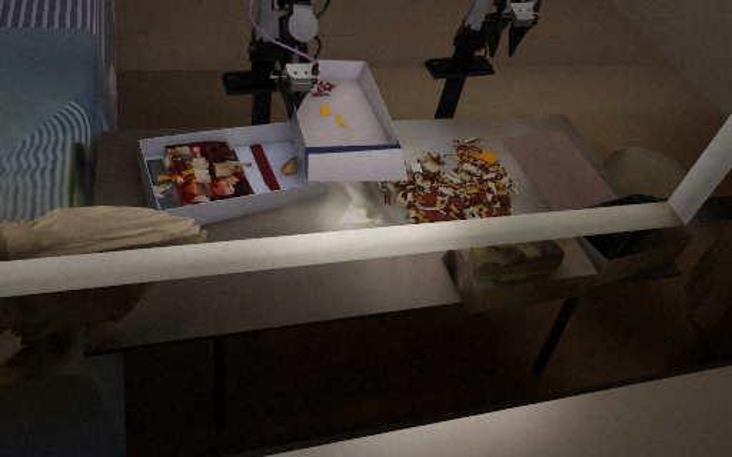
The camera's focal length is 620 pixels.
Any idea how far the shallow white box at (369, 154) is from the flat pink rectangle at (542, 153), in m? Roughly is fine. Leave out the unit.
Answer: 0.7
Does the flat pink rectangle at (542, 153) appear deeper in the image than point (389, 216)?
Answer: yes
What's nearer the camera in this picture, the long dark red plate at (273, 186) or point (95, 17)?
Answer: long dark red plate at (273, 186)
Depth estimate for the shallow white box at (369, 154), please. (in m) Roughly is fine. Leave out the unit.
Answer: 1.2
